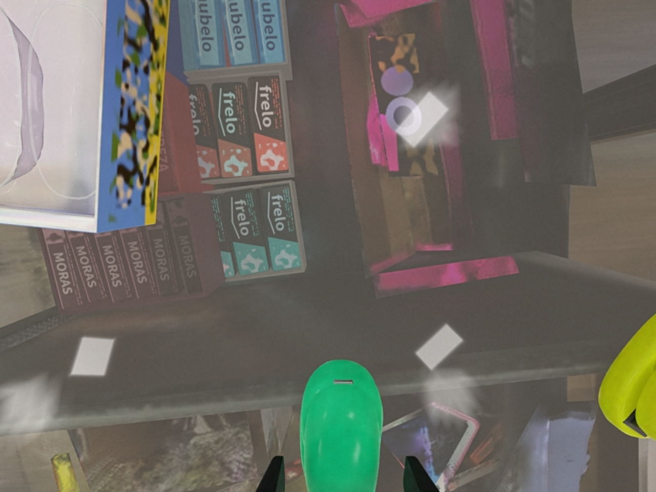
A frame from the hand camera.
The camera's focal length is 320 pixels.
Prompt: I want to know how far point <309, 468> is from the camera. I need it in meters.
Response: 0.108 metres

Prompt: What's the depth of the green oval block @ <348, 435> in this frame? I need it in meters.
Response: 0.104 metres

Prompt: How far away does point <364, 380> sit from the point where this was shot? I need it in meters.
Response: 0.114 metres

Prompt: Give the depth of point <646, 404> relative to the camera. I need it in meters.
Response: 0.113 metres

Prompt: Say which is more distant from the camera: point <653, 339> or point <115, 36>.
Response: point <653, 339>

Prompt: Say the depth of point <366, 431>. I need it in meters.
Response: 0.105 metres

